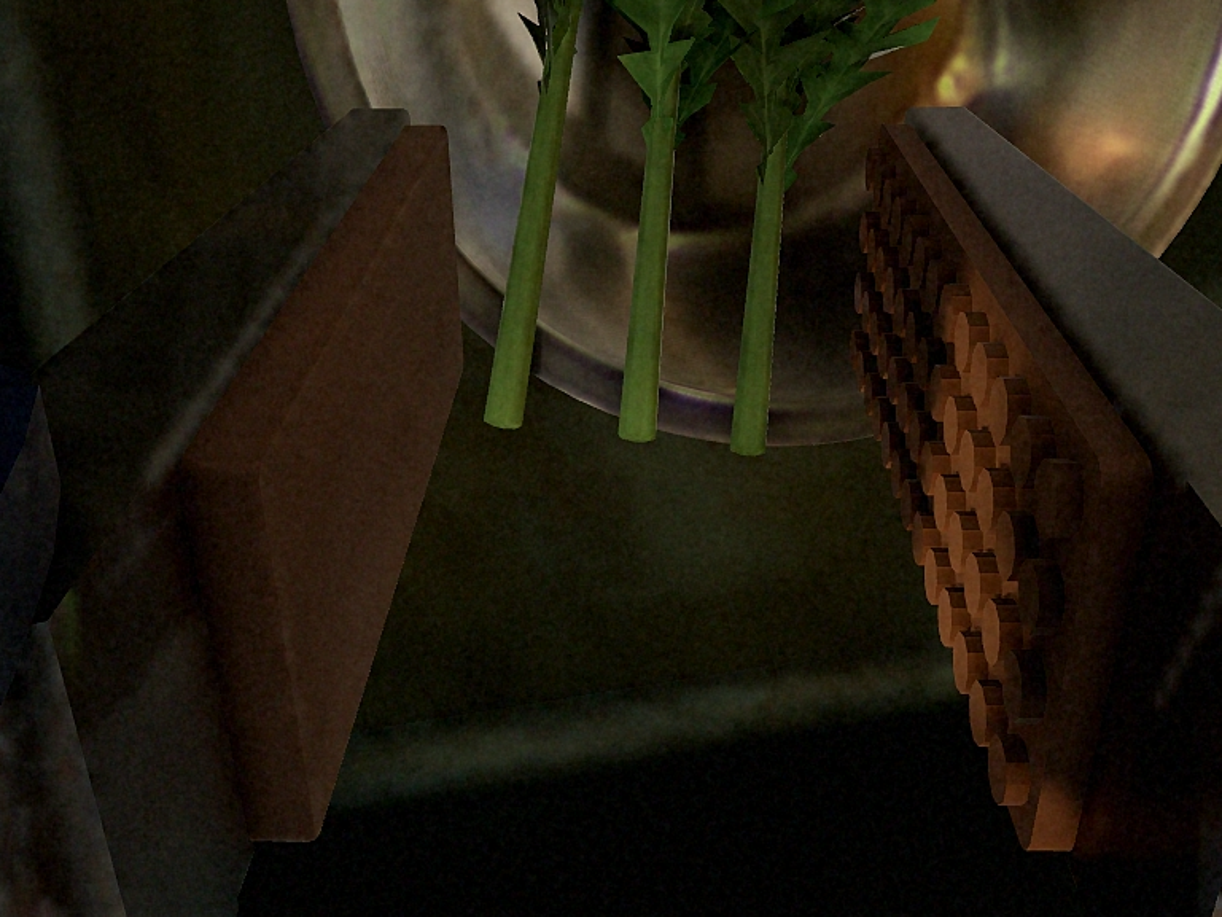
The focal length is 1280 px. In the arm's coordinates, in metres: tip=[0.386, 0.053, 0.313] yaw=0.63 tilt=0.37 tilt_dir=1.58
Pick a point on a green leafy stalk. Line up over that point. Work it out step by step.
Green leafy stalk: at (505, 408)
Where the gripper would land: (449, 216)
Error right in the image ≈ 0.006 m
Error up in the image ≈ -0.041 m
Image right, in the arm's axes = (cos(yaw), sin(yaw)) = (cos(0.63), sin(0.63)) = (0.808, 0.589)
Image up, in the arm's axes = (-sin(yaw), cos(yaw)) = (-0.589, 0.808)
Move = error right × image right + error up × image up = 0.006 × (0.808, 0.589) + (-0.041) × (-0.589, 0.808) = (0.029, -0.030) m
New position = tip + move = (0.386, 0.053) + (0.029, -0.030) = (0.415, 0.023) m
Length of the move = √(0.029² + (-0.030)²) = 0.042 m
Lined up to begin with (within 0.02 m)? 0.042 ≥ 0.02, so no
